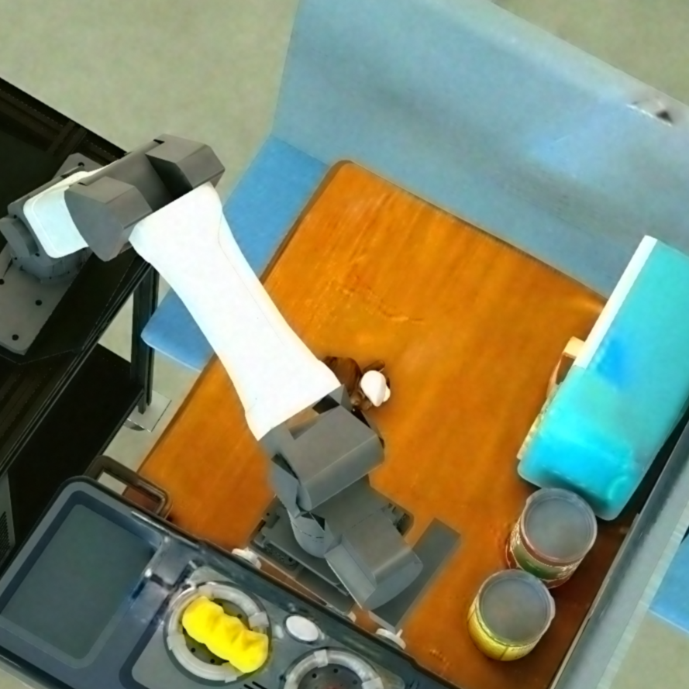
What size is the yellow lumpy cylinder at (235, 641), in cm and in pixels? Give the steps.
Physical span: about 8.0 cm
Edge pixels: (185, 610), (265, 660)
Apparent span = sqrt((265 - 185)^2 + (660 - 610)^2) = 94 px
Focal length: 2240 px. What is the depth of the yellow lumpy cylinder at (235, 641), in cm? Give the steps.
Distance = focal length * physical span / apparent span = 2240 * 8.0 / 94 = 190.6 cm
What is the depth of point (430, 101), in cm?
218.1
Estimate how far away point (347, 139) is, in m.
2.305
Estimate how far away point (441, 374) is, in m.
2.071
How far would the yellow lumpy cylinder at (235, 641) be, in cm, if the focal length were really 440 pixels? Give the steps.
Distance = focal length * physical span / apparent span = 440 * 8.0 / 94 = 37.4 cm
